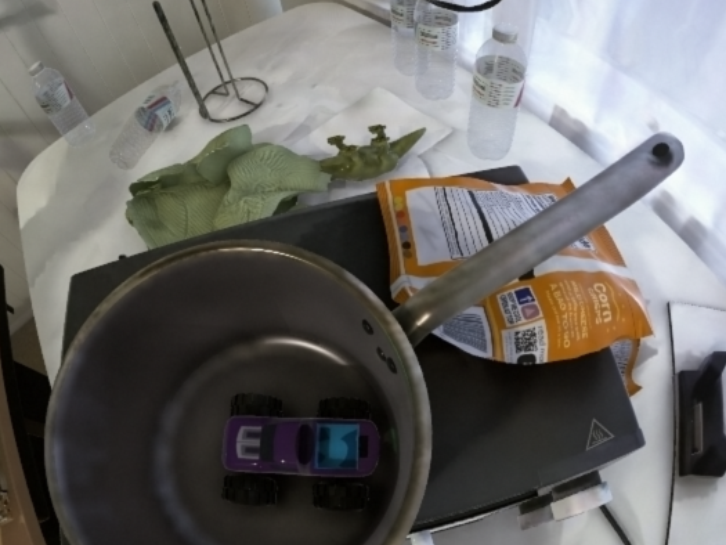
The 3D distance between the white board at pixel [696, 522] and the purple toy car at pixel [271, 448] comes to 46 cm.
Between the water bottle at pixel [498, 62] and the purple toy car at pixel [271, 448], the more distant from the lens is the water bottle.
The straight-line distance between the green dinosaur at pixel [347, 170] and the black plastic bracket at pixel [697, 408] is 50 cm.
Relative to the camera, the black plastic bracket at pixel [697, 408] sits at a depth of 35 cm.
The depth at the white board at pixel [696, 522] is 31 cm.
